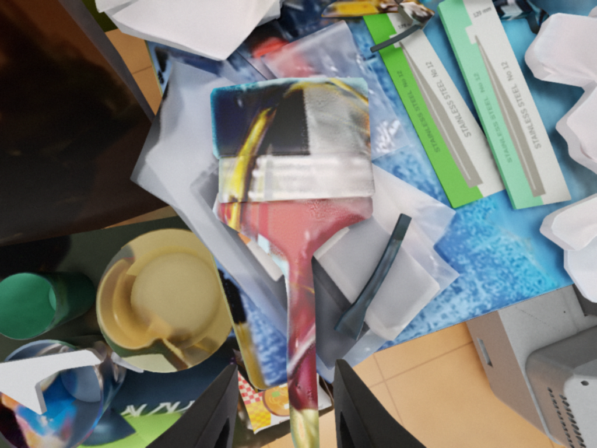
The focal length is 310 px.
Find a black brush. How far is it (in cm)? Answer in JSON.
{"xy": [351, 327], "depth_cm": 20.1}
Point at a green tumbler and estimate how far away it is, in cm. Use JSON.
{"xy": [63, 296], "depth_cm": 42.0}
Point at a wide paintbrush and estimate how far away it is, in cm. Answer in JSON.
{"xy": [305, 184], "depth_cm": 20.0}
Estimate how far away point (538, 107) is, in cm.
23.9
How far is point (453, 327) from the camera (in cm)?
96.1
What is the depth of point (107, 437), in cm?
48.8
